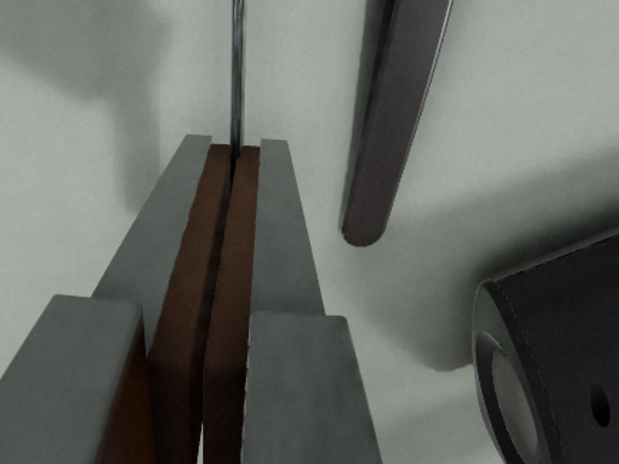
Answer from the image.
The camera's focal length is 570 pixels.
What's the distance to the dark tweezers at (419, 33) from the camera position?
89 mm
Between the spot at (39, 166) and the dark tweezers at (419, 33), what's the distance?
72 mm
So how far away from us is the spot at (372, 303) in this picture?
150 mm
So how far away from us is the spot at (87, 39) in this picture?
82 mm
Order the spot at (27, 70) and the spot at (512, 162) by distance to the camera: which is closest?
The spot at (27, 70)
